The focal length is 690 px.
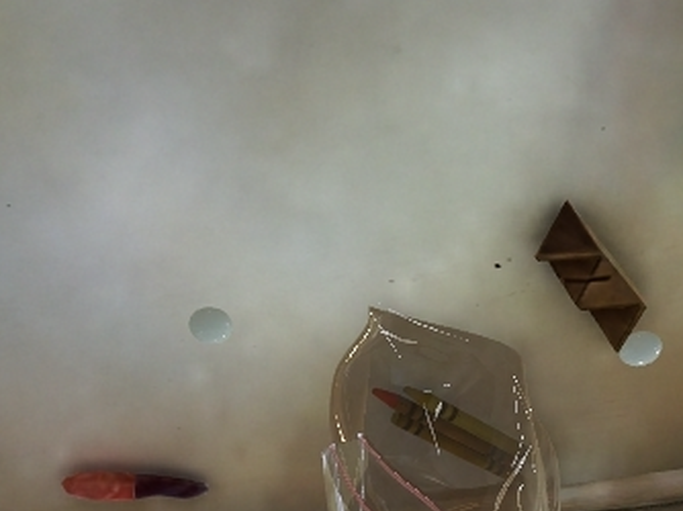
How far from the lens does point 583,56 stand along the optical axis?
0.242m

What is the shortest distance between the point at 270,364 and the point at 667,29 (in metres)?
0.209

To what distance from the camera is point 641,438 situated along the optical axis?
1.142 ft

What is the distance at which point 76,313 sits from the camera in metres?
0.303

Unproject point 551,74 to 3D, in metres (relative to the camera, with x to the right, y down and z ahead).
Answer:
(0.074, -0.064, 0.246)

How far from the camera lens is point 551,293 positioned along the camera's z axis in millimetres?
298

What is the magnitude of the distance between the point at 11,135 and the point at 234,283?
3.96 inches

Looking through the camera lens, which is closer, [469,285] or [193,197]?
[193,197]

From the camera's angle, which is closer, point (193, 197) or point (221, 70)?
point (221, 70)

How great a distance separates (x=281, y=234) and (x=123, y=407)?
0.420 feet

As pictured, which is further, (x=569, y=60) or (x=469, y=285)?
(x=469, y=285)

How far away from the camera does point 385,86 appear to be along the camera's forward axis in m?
0.248

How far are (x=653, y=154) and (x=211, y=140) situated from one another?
0.166 metres

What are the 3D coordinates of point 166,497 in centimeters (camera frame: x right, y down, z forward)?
(-9.5, 13.2, 37.3)

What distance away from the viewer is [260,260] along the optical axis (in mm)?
288

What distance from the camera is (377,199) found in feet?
0.894

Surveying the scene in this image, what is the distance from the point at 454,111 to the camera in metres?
0.253
